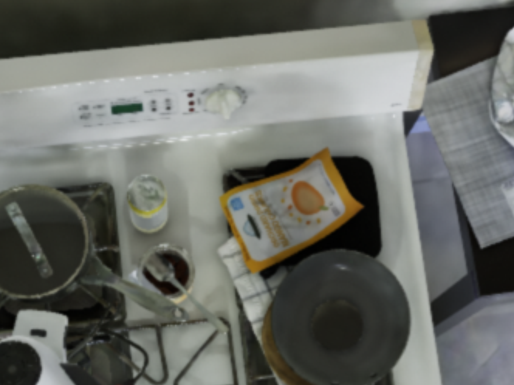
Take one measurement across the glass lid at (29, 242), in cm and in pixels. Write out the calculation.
Physical size ≈ 16.6 cm
Endpoints: (29, 183), (29, 298)
Size in the image = 298 - 183 = 115 px
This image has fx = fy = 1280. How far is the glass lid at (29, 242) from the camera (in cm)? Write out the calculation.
Distance from the camera = focal length × physical size / size in the image = 1280 × 16.6 / 115 = 184.8 cm
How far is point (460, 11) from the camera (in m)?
2.278
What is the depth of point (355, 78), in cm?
180.7
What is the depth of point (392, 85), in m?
1.836
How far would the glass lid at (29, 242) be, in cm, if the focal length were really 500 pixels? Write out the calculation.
Distance from the camera = focal length × physical size / size in the image = 500 × 16.6 / 115 = 72.2 cm
